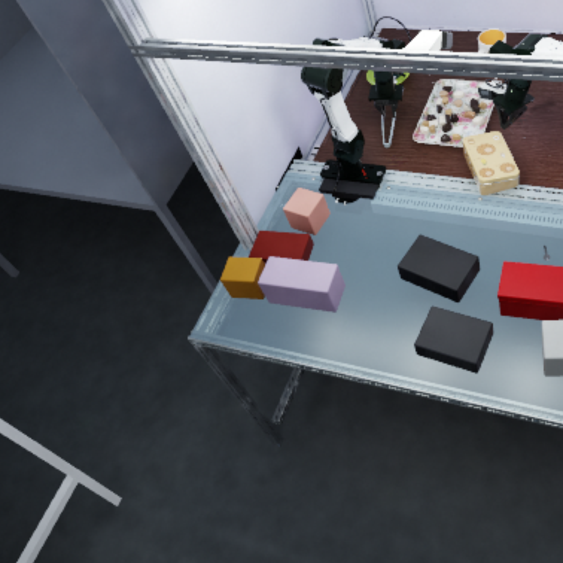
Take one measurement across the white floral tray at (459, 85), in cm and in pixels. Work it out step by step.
Real size ≈ 21.4 cm
Opposite edges: (424, 109), (489, 116)
Size in the image = √((489 − 424)² + (116 − 109)²) = 65 px
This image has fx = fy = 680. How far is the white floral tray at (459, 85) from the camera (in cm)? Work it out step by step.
Distance = focal length × real size / size in the image = 680 × 21.4 / 65 = 223.9 cm
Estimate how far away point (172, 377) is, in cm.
267.2
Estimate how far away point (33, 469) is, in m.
2.536
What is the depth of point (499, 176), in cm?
189.1
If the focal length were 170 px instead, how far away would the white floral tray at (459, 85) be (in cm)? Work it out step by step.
Distance = focal length × real size / size in the image = 170 × 21.4 / 65 = 56.0 cm
